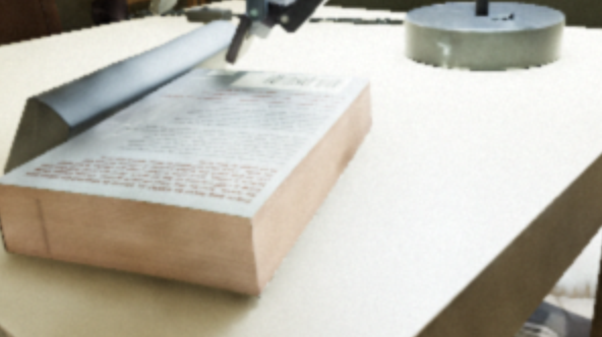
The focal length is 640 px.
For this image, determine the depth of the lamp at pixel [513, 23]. ~0.467 m
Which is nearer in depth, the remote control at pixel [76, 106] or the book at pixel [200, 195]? The book
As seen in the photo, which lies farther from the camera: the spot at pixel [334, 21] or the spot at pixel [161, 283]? The spot at pixel [334, 21]
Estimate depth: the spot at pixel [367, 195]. ~0.282 m
